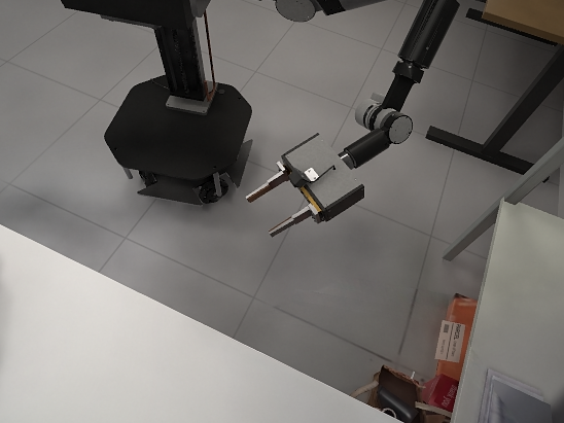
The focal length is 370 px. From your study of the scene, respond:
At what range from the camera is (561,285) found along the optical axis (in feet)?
3.405

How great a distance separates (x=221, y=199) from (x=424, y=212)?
95.5 centimetres

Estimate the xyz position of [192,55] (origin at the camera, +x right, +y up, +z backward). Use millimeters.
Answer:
(-316, 562, -1327)

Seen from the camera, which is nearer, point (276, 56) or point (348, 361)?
point (348, 361)

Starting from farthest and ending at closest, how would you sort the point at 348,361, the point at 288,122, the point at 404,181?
the point at 288,122 → the point at 404,181 → the point at 348,361

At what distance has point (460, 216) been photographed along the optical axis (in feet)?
5.623

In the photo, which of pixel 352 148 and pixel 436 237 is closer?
pixel 352 148

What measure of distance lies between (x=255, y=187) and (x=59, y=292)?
1087 mm

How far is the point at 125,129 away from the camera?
4.817 feet

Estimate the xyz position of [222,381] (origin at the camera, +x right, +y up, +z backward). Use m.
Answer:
(-0.104, -0.302, -0.661)

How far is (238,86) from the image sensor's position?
6.791ft

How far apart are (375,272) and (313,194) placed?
103.2cm

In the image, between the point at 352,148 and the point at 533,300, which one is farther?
the point at 533,300

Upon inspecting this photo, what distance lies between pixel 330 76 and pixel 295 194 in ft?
2.848

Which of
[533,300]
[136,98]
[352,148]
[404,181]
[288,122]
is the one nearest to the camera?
[352,148]

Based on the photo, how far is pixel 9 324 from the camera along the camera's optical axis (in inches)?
27.33

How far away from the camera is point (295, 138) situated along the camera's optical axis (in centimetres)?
190.3

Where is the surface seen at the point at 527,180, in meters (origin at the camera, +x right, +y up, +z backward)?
(0.745, 0.094, -1.076)

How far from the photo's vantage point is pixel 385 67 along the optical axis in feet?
7.331

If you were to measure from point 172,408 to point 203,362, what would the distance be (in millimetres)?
84

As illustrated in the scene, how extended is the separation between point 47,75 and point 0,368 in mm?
1863

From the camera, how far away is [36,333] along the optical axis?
688 millimetres

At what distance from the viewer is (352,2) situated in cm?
76.3
